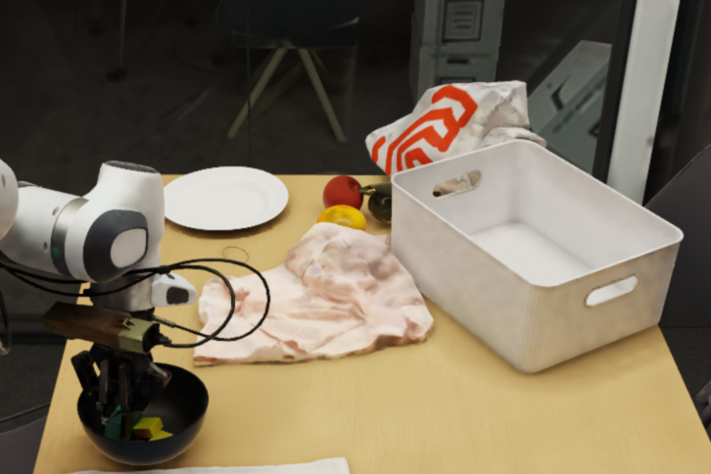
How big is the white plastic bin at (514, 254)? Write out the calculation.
True size ≈ 46.3 cm
Edges: (392, 175), (646, 328)
Size in the image = √((646 − 392)² + (328 − 175)²) = 297 px
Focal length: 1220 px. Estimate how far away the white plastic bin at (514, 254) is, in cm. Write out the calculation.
Depth = focal length × true size ÷ size in the image = 1220 × 46.3 ÷ 297 = 190.2 cm
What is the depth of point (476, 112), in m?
2.10
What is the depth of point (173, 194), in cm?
220.0
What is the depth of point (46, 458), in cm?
161.4
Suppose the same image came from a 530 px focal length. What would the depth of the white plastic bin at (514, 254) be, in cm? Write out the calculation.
Depth = focal length × true size ÷ size in the image = 530 × 46.3 ÷ 297 = 82.6 cm
